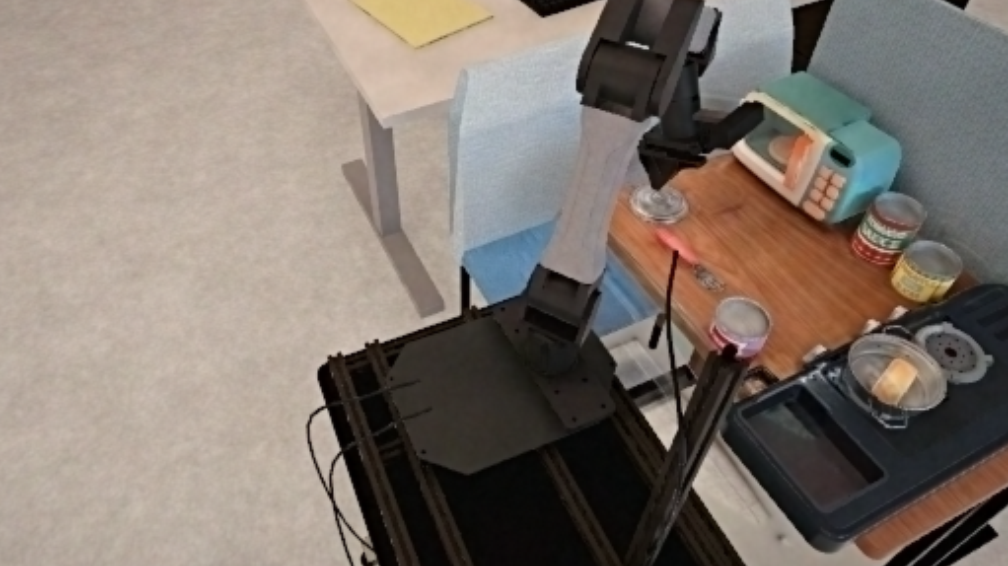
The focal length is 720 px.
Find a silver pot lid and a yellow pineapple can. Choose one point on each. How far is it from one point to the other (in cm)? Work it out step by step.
Silver pot lid: pixel (649, 200), depth ≈ 111.7 cm
Yellow pineapple can: pixel (906, 284), depth ≈ 97.4 cm
Offset in the image plane ≈ 32.6 cm
Depth offset = 111.7 - 97.4 = 14.3 cm
Straight-line distance = sqrt(offset in the image plane^2 + depth offset^2) = sqrt(32.6^2 + 14.3^2) = 35.6 cm
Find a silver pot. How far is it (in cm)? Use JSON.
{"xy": [928, 381], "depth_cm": 82.4}
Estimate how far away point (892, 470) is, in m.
0.769
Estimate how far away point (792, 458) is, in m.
0.812
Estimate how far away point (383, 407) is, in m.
0.956
